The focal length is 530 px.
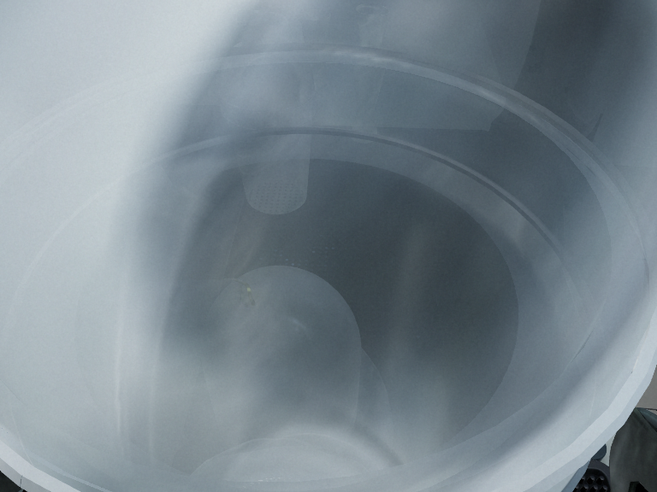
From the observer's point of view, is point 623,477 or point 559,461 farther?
point 623,477

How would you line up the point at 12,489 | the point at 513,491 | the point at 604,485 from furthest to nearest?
the point at 604,485
the point at 12,489
the point at 513,491

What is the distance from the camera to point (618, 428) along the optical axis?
0.046 m

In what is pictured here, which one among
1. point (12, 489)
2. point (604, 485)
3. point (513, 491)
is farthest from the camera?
point (604, 485)

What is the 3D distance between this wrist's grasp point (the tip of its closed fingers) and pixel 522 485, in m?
0.058

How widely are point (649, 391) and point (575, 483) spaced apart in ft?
5.457

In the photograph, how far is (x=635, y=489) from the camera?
0.287 feet

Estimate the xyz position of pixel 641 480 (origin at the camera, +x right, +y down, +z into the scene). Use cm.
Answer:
(5.0, 3.7, 8.5)

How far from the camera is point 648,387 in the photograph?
1454 millimetres

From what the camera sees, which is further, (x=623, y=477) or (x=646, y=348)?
(x=623, y=477)

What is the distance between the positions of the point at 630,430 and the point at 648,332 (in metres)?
0.048

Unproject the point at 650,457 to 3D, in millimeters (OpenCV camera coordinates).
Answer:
(51, 33, 83)

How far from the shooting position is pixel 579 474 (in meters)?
0.062

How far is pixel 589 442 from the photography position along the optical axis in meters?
0.044

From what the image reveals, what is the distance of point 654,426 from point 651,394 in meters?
1.626

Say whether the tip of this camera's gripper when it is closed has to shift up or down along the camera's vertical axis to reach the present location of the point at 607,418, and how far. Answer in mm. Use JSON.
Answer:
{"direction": "up", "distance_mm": 18}

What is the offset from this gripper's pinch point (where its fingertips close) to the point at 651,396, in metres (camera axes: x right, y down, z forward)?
(0.869, 0.375, 1.335)

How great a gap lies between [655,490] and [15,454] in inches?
3.41

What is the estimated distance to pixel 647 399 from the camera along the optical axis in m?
1.426

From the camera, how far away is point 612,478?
0.096m

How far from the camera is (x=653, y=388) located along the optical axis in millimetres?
1452

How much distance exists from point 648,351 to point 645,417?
4.9cm

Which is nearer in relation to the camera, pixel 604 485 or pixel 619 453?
pixel 619 453

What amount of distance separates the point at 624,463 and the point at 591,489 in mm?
318

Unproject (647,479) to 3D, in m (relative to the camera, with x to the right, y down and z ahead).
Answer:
(0.050, 0.037, 0.083)

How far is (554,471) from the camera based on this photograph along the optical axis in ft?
0.139

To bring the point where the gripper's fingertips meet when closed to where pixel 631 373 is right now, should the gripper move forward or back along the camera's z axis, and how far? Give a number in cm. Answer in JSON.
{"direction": "back", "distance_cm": 4.8}
